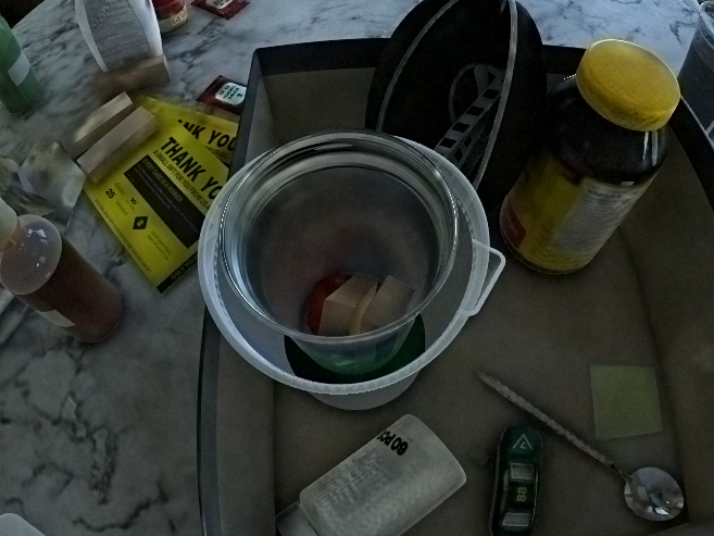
camera-to-clear cup @ column 274, row 272 distance: 10 in
the plastic bottle @ column 112, row 27 depth value: 15 in
true distance the clear cup @ column 274, row 272 to the plastic bottle @ column 112, row 27: 12 in
depth of the toy car @ column 510, row 475: 10 in
